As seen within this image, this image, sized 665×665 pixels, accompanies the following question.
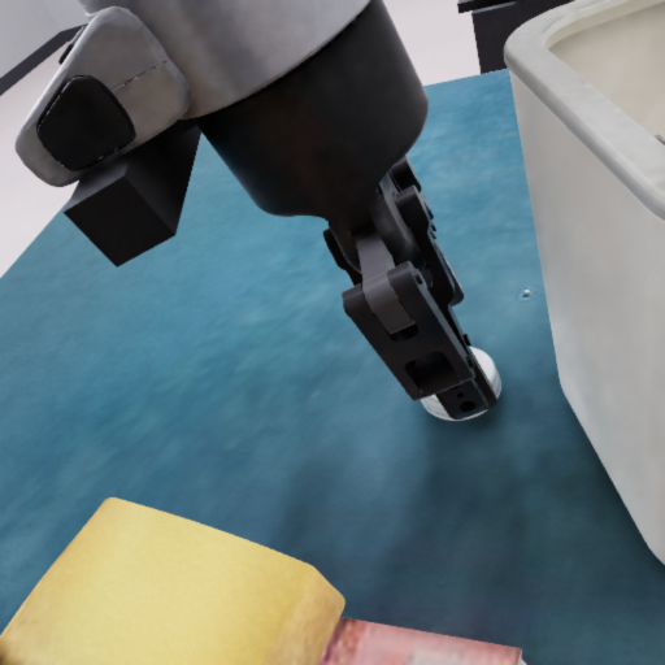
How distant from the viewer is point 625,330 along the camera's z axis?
181mm

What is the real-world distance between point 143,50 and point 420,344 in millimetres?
124

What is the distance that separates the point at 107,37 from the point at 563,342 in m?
0.197

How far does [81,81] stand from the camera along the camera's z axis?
19.0 cm

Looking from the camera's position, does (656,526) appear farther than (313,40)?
Yes

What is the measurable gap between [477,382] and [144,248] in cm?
14.5

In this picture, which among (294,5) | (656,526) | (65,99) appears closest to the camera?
(294,5)

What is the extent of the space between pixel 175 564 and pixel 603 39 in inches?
9.05

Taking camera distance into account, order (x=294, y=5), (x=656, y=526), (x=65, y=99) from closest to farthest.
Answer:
1. (x=294, y=5)
2. (x=65, y=99)
3. (x=656, y=526)

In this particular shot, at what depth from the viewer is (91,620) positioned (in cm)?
20.7

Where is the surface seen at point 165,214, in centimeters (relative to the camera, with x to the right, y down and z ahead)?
(-5.5, -3.9, 21.3)

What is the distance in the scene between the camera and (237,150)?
0.211 m

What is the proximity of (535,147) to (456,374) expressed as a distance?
0.082 m

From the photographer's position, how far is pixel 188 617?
0.649ft

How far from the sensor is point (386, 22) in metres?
0.205

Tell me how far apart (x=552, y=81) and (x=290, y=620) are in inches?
6.79

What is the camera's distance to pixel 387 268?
21.2 cm

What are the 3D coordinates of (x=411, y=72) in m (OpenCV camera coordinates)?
(0.026, -0.087, 0.217)

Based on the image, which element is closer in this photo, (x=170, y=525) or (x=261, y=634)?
(x=261, y=634)

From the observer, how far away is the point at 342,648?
209 millimetres

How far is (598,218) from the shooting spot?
172 mm

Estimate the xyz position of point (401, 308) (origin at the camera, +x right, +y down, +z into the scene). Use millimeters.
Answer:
(22, -8, 209)

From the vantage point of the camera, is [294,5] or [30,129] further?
[30,129]
